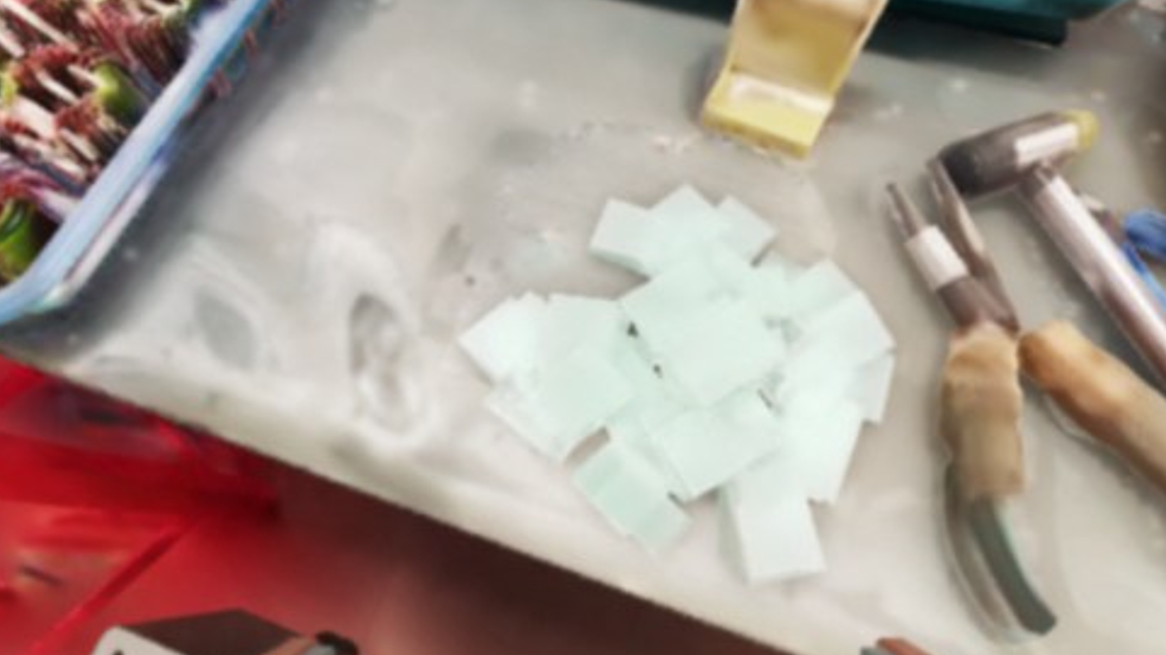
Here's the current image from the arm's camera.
Width across the green spacer at column 709, row 362, please. Use inches.
0.9 in.
What length does the green spacer at column 709, row 362 have in inches?
1.3 in.
how far away is the green spacer at column 709, row 362 from the camera in this shot
Use inches.
7.9 in.
